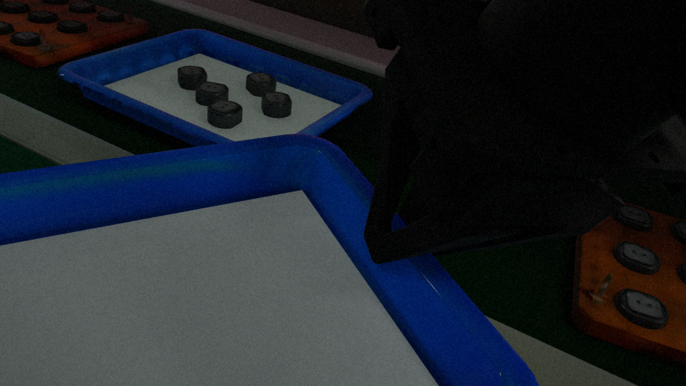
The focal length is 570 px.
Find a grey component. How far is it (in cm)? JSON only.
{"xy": [278, 103], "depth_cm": 48.2}
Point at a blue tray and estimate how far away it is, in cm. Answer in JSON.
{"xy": [106, 74], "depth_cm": 50.0}
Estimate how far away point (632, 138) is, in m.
0.144
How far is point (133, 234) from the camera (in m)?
0.237
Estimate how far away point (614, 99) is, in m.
0.133
